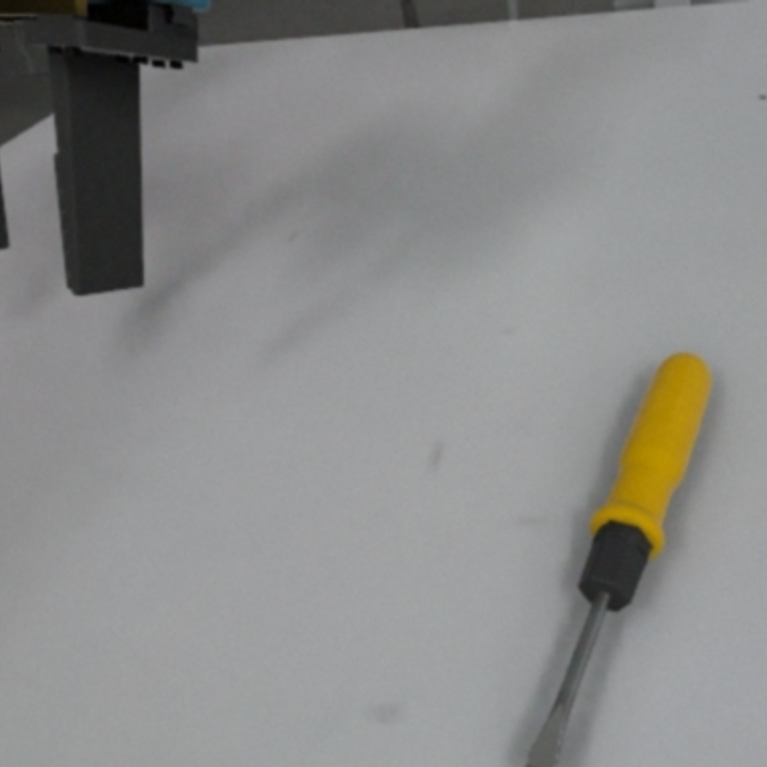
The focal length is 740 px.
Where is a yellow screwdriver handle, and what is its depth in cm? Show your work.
Pixel: (678, 397)
Opposite edges: (627, 438), (687, 464)
Apparent span = sqrt((687 - 627)^2 + (464 - 438)^2) = 65 px
Real span: about 1.8 cm
Distance = focal length * real span / apparent span = 740 * 1.8 / 65 = 20.5 cm
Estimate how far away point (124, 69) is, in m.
0.22
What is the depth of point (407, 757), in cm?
16.7
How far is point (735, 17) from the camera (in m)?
0.52
